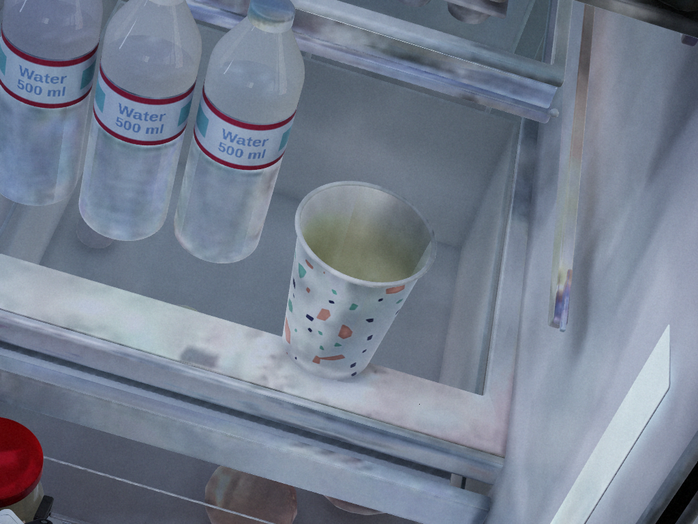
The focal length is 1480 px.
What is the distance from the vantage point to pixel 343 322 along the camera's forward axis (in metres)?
0.934

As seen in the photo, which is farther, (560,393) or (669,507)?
(560,393)

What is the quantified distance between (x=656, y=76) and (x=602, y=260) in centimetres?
11.2

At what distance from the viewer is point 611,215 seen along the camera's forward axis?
0.881m

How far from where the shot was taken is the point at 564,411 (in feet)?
2.812

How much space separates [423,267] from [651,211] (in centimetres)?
17.8

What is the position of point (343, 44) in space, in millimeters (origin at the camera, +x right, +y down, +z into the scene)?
(-3, -147, 1000)

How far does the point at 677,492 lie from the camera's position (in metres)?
0.635

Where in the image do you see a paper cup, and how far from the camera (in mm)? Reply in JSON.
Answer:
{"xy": [365, 248], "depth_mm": 991}

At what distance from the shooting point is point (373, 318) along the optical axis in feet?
3.063

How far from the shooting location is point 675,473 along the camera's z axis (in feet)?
2.055

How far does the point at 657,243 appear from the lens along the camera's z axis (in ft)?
2.487

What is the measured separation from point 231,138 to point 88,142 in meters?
0.107

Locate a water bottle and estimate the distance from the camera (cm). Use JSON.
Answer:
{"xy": [225, 157], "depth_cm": 96.3}

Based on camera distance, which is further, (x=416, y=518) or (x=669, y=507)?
(x=416, y=518)

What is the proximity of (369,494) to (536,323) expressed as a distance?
16.2 centimetres

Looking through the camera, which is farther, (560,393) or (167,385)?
(167,385)

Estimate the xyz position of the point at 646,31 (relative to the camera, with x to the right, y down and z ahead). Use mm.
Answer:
(187, -145, 931)

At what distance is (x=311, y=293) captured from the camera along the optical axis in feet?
3.049
